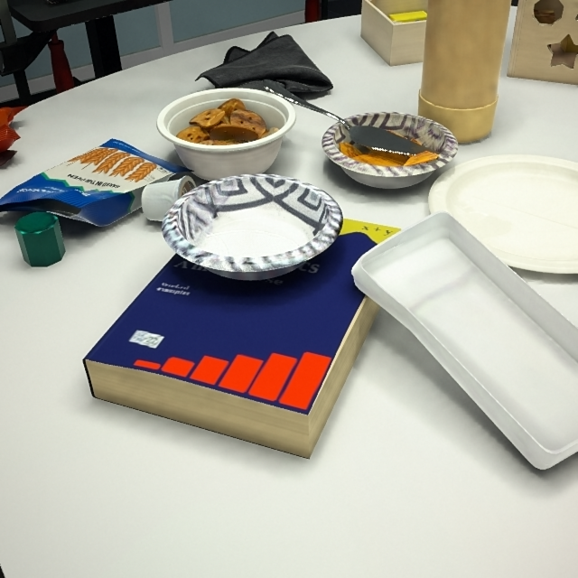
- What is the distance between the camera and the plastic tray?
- 601 mm.
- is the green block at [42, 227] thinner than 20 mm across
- No.
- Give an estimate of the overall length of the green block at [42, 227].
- 55 mm.
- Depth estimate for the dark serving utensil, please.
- 861 mm.
